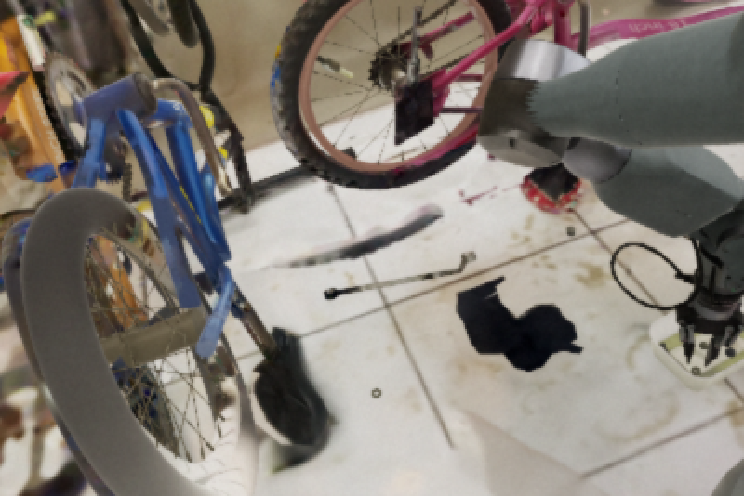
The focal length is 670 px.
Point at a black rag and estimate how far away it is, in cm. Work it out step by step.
Location: (547, 339)
Edges: (470, 343), (555, 305)
Apparent size = sqrt((555 - 470)^2 + (343 - 305)^2) = 93 px
Real size ≈ 17.1 cm
Distance from the camera = focal length * real size / apparent size = 670 * 17.1 / 93 = 123.2 cm
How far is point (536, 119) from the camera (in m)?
0.590
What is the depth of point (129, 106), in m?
0.820
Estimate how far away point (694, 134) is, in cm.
46.5
